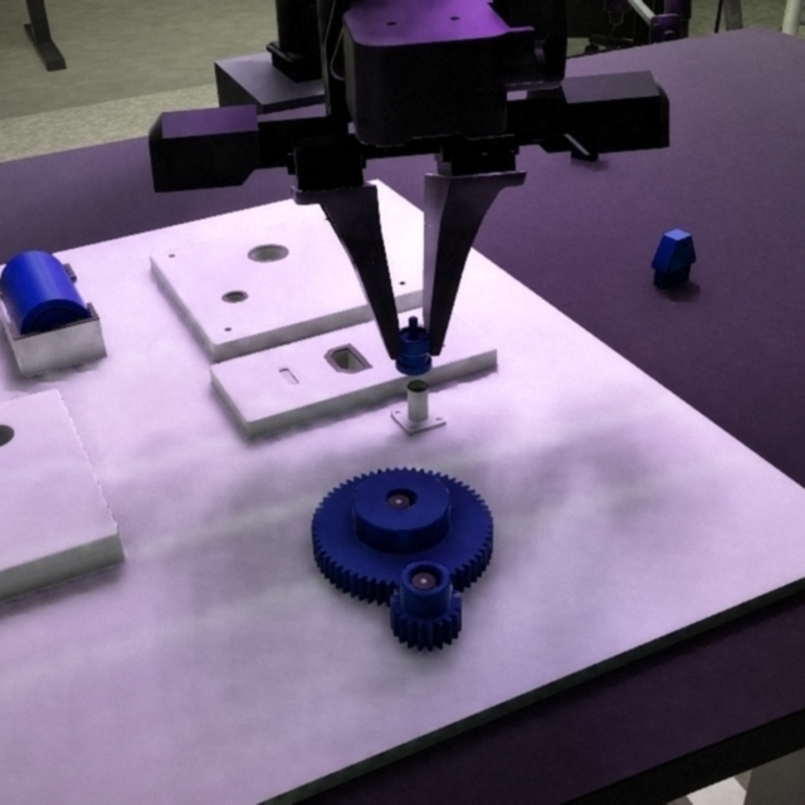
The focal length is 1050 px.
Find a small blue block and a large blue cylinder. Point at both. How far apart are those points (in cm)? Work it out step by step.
Small blue block: at (673, 245), depth ≈ 51.0 cm
Large blue cylinder: at (54, 305), depth ≈ 47.0 cm
Offset across the image ≈ 29.2 cm
Depth offset = 51.0 − 47.0 = 4.0 cm
Total distance = √(offset across the image² + depth offset²) = √(29.2² + 4.0²) = 29.5 cm
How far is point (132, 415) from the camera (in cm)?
44.6
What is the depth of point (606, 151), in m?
0.374
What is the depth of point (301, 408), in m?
0.428
